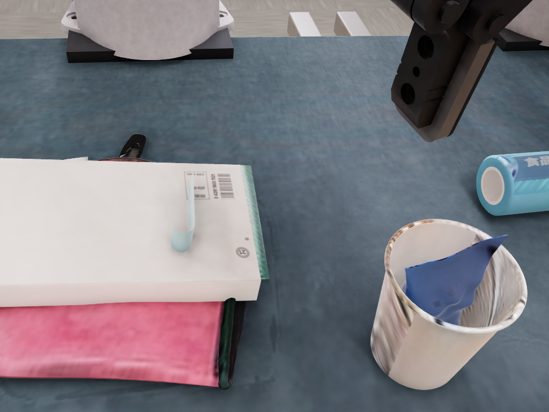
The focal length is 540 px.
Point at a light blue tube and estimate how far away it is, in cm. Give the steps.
Position in the image: (512, 194)
Endpoints: (511, 154), (515, 213)
Size in the image = sqrt((515 - 511)**2 + (213 - 154)**2) = 59 px
Physical size ~ 4.8 cm
Distance from the camera = focal length * physical size / size in the image = 540 * 4.8 / 59 = 43.9 cm
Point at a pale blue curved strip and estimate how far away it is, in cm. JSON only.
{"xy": [176, 246], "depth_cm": 34.1}
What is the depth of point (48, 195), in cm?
36.0
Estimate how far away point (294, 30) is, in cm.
73.3
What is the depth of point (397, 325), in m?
0.297
